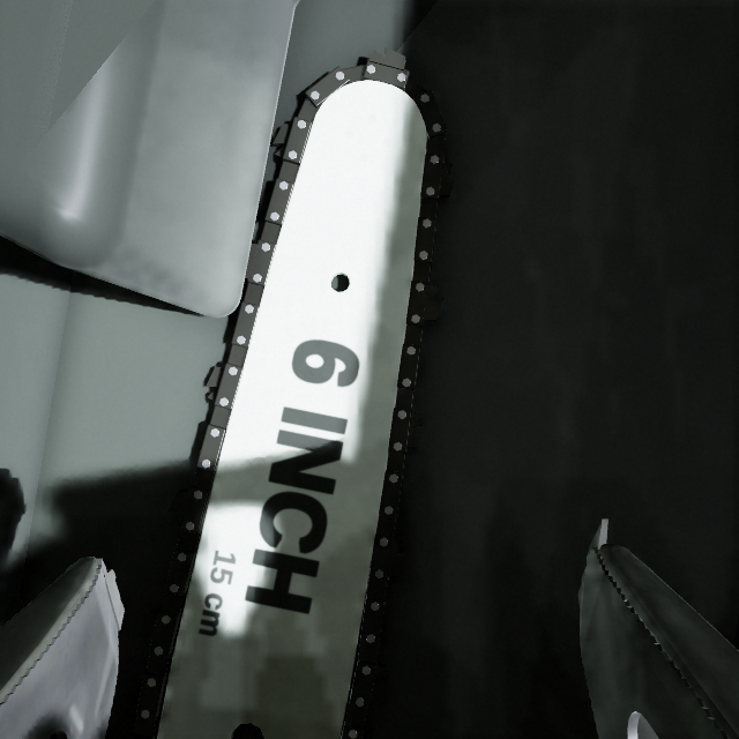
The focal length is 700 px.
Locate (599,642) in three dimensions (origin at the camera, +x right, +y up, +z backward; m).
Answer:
(0.028, -0.033, -0.085)

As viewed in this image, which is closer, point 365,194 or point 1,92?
point 1,92

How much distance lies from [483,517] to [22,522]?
95 millimetres

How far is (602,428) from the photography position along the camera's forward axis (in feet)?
0.474

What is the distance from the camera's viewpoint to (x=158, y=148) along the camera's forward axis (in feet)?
0.267

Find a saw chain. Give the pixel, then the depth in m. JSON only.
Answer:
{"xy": [187, 520], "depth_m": 0.142}

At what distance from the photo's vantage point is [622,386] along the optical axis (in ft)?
0.474

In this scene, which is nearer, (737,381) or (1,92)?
(1,92)

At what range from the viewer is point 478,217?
0.145 meters

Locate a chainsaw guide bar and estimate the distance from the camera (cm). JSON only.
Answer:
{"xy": [300, 425], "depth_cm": 14.1}

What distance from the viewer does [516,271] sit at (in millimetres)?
145

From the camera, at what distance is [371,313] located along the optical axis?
141 mm

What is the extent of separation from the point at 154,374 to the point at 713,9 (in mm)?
139

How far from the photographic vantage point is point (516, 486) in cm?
14.5

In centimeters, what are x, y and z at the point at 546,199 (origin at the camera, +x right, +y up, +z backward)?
(3.7, 3.5, -14.5)

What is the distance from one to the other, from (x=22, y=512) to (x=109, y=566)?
0.021 metres

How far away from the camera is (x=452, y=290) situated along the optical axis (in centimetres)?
14.5
